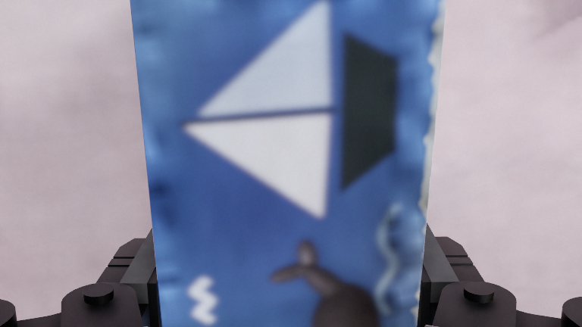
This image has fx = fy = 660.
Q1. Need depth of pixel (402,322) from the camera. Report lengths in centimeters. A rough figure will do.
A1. 12

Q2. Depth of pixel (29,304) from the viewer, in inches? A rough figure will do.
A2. 10

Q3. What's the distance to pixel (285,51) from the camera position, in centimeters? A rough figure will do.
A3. 10

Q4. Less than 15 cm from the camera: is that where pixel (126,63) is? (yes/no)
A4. No

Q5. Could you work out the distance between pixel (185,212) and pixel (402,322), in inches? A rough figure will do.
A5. 2

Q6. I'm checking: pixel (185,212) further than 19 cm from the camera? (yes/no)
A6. No

